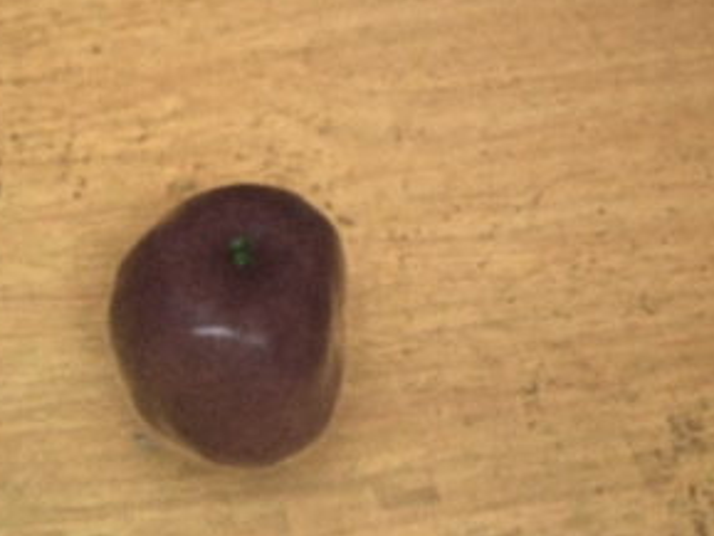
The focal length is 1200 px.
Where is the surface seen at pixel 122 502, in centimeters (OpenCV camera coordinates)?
(-5.7, 5.7, 28.2)

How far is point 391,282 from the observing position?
0.334 m

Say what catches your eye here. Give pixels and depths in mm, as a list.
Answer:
- dark purple fruit [260, 263]: 263 mm

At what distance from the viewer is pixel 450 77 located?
38.3cm

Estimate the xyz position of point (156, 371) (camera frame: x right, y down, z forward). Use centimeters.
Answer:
(-4.3, 2.2, 25.3)

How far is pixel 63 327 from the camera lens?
30.9 centimetres

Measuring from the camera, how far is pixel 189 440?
0.264 m

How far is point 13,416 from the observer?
0.292 metres

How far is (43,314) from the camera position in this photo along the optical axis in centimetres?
31.1

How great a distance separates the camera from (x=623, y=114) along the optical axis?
384 mm

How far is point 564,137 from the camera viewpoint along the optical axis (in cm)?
37.5
